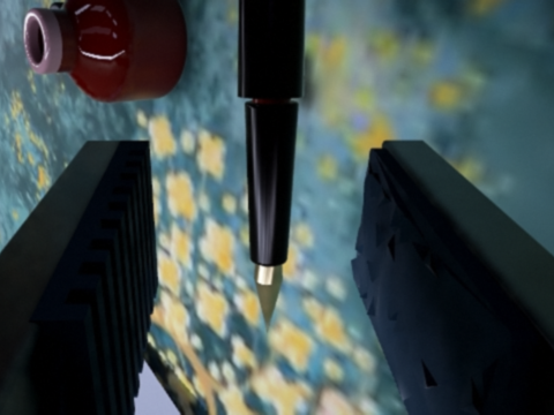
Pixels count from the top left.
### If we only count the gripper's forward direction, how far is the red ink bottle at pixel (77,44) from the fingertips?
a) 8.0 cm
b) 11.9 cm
b

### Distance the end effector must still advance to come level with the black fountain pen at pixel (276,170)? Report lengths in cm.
1.5 cm

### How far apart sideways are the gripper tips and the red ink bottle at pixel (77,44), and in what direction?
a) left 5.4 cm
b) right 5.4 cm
a

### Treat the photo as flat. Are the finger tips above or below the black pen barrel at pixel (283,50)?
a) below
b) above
a

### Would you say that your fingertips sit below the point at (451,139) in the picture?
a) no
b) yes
b

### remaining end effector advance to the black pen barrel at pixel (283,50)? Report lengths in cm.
1.7 cm

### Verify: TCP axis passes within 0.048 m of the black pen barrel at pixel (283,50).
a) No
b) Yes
b

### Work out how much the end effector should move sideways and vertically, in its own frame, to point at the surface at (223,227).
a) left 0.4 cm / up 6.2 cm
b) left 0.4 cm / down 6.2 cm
b

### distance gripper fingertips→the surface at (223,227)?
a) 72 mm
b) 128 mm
b

